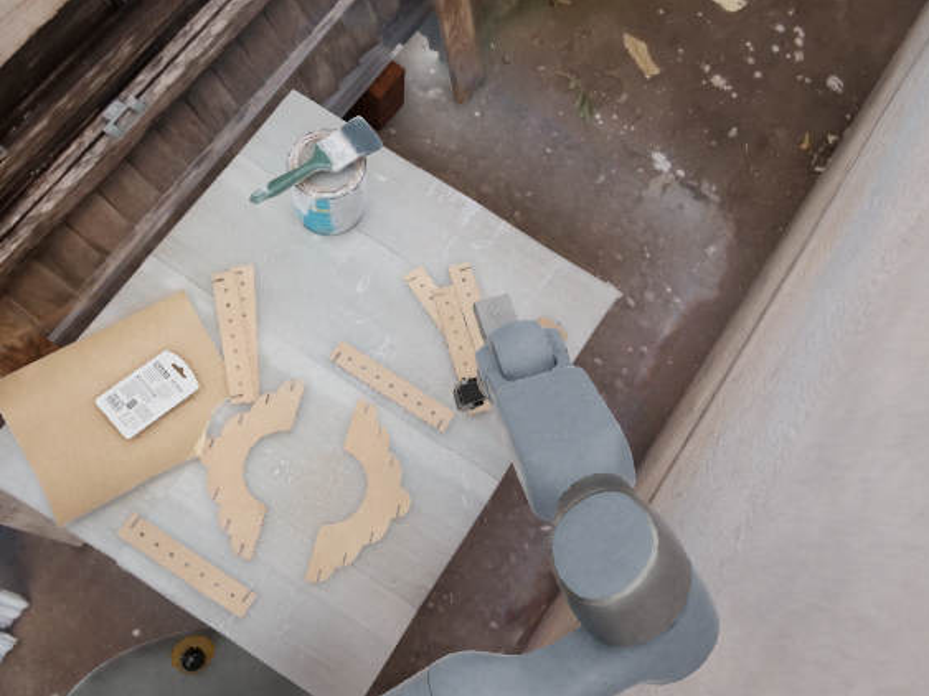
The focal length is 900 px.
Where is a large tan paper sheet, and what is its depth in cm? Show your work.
Location: (65, 408)
Edges: (87, 336), (156, 474)
Size in the image = sqrt((156 - 87)^2 + (474 - 336)^2) = 154 px
True size: about 21.5 cm
Distance = focal length * true size / size in the image = 900 * 21.5 / 154 = 125.6 cm
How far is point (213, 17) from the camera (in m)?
1.623
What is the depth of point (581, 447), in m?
0.775
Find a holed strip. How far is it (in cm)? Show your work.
Location: (164, 548)
Edges: (123, 523), (249, 606)
Size in the image = sqrt((249 - 123)^2 + (606 - 523)^2) = 151 px
True size: about 20.0 cm
Distance = focal length * true size / size in the image = 900 * 20.0 / 151 = 119.2 cm
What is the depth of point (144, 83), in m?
1.556
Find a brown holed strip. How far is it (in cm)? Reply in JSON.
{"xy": [248, 309], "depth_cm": 130.8}
